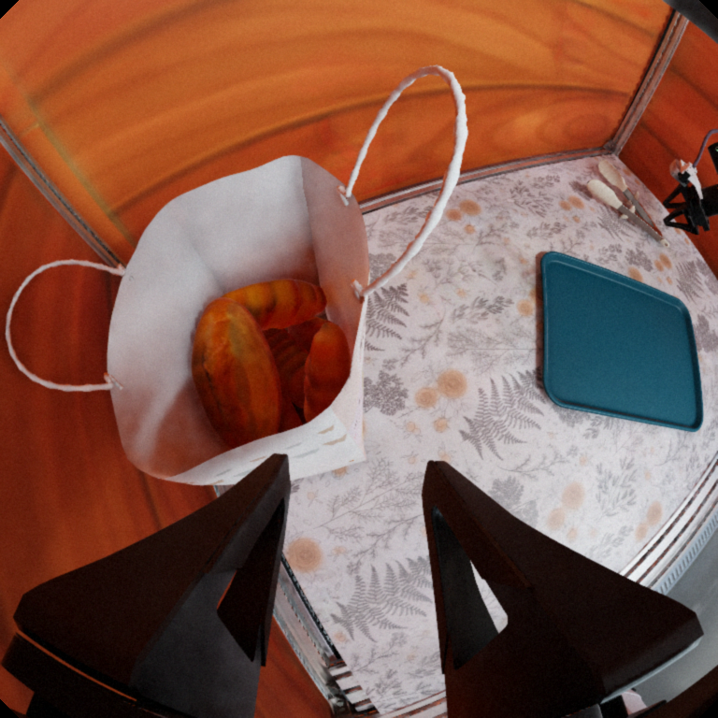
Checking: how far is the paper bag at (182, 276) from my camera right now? That's 10.2 in.
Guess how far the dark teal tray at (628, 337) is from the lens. Depth: 17.8 in.
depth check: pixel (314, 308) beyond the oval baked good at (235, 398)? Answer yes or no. yes
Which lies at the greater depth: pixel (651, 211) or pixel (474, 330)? Pixel (651, 211), by depth.
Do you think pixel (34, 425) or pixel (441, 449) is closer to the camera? I'd say pixel (34, 425).
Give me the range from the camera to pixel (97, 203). I'd estimate 12.6 in.
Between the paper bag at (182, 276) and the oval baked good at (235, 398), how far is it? It comes to 4.5 in.
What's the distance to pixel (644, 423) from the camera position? Around 15.9 in.
